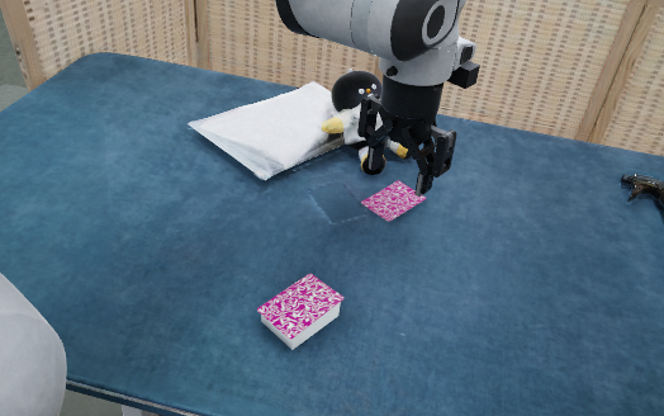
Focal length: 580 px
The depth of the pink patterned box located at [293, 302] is 67 cm.
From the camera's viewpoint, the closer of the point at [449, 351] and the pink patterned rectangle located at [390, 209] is the point at [449, 351].
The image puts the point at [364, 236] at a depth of 81 cm.
